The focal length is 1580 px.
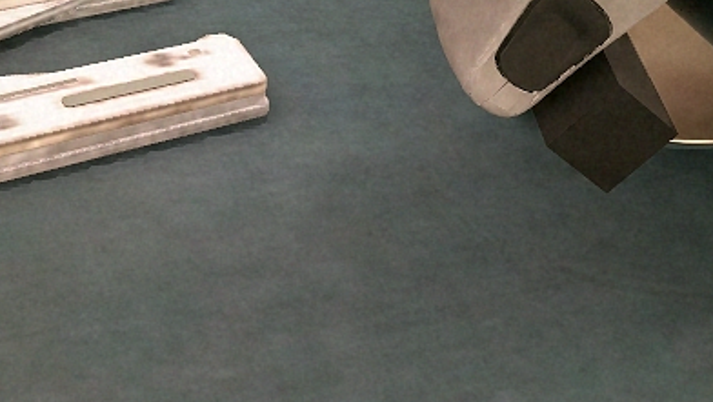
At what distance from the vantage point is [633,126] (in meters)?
0.408

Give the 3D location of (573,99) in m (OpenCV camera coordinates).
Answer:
(0.056, -0.026, 0.409)

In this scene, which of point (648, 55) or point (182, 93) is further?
point (648, 55)

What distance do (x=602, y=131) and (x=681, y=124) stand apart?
129 mm

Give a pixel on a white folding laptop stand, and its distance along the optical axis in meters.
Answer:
[28, 108], 0.485 meters

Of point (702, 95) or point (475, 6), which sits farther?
point (702, 95)

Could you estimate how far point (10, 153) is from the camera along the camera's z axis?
0.475 metres

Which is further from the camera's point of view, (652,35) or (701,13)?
(652,35)

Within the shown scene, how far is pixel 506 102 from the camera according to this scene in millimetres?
414

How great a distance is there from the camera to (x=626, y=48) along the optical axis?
43.5 cm

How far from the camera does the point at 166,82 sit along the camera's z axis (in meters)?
0.501

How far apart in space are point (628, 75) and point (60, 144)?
177mm

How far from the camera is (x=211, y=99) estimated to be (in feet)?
1.642

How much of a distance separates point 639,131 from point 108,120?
0.168 meters

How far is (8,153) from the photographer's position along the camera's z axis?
1.556 feet

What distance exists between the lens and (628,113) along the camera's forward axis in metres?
0.405

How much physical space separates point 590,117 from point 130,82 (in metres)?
0.163

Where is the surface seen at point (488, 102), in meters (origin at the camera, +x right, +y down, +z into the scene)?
(0.035, -0.026, 0.414)
